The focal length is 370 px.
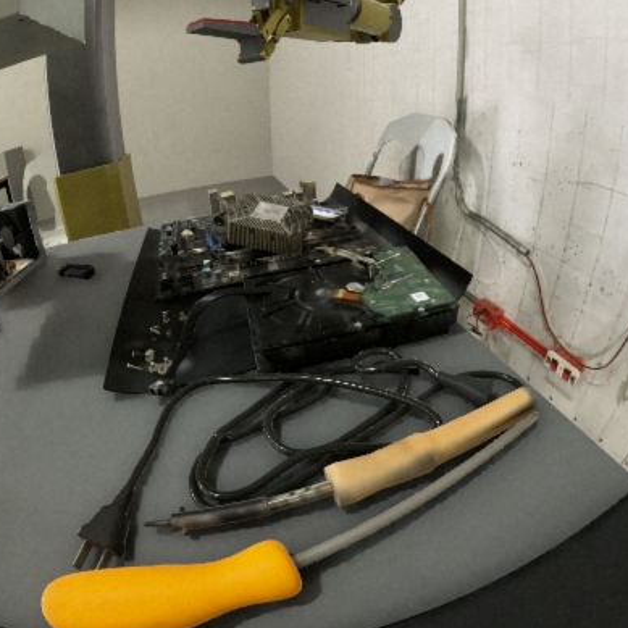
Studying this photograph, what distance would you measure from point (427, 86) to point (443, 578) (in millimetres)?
1358

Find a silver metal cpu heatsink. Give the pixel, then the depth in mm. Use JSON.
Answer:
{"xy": [272, 226], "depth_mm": 327}

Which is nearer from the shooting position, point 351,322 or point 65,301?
point 351,322

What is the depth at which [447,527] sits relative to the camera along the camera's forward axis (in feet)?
0.46

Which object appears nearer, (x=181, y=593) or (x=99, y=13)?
(x=181, y=593)

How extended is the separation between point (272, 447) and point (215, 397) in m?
0.05

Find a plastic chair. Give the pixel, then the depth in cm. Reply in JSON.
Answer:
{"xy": [412, 128], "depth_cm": 112.4}

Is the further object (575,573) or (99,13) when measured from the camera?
(99,13)

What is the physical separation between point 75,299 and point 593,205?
37.37 inches

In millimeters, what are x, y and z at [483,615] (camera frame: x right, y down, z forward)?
(54, 113, 94)

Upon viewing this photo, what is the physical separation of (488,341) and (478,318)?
0.314ft

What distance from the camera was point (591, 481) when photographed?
13.8 centimetres

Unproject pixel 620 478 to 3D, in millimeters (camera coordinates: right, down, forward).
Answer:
(152, 95, 133)

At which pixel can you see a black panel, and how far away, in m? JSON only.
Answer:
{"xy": [141, 301], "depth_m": 0.314}

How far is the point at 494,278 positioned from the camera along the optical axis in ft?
3.41

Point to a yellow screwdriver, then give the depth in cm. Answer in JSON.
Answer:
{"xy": [242, 575], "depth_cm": 11.2}

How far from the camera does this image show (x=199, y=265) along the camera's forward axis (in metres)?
0.35

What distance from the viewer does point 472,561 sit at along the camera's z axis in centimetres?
12.5

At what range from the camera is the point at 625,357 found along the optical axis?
0.64m

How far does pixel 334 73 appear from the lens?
1.77 meters

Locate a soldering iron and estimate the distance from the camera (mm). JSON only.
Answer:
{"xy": [507, 414], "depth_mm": 169}

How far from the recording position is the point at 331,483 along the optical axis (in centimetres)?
15.4
